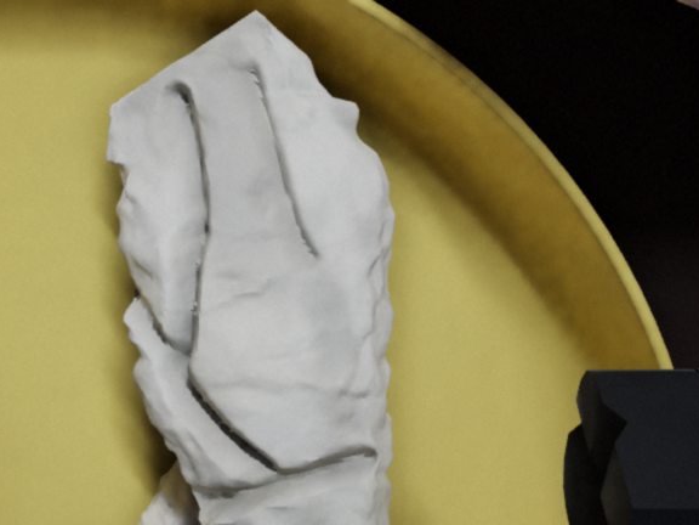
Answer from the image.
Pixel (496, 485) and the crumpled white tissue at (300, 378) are 0.047 m apart.
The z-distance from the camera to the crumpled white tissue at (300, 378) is 0.137 m.
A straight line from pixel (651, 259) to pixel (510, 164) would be 0.033 m long.
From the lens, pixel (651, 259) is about 0.169 m away.
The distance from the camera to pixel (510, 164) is 0.151 m.
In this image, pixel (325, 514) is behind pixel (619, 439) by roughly 0.054 m.
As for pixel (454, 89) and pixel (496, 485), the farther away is pixel (496, 485).
